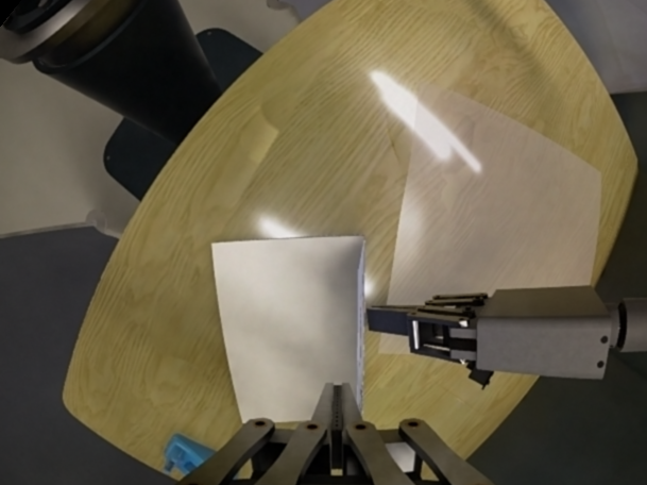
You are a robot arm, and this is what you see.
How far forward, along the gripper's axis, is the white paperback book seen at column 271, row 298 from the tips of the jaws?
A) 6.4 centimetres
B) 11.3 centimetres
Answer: B
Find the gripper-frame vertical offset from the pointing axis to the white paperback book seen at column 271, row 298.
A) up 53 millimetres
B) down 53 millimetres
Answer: A
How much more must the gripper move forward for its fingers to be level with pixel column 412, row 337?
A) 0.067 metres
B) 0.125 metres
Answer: A
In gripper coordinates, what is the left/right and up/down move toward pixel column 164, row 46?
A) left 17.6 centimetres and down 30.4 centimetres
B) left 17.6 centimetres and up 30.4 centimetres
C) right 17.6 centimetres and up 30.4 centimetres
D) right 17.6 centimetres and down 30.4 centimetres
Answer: B
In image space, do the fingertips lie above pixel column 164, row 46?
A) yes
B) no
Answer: B
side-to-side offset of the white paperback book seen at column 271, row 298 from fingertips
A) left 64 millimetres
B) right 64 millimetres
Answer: A
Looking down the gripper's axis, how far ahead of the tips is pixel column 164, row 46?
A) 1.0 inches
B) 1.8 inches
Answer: A
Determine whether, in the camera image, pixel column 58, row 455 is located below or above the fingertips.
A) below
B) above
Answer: A
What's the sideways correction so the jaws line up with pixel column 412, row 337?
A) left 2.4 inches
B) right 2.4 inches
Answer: B
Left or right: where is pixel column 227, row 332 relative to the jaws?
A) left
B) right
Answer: A
